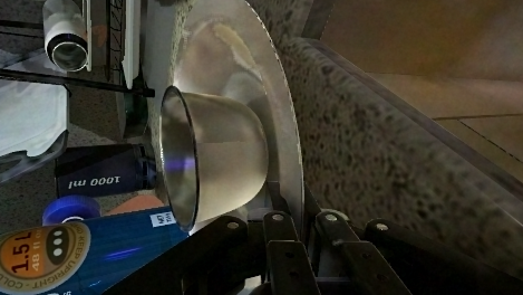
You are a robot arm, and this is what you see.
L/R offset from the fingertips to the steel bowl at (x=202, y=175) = 46 millimeters left.
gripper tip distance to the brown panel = 230 millimeters.
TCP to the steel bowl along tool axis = 16 millimeters.
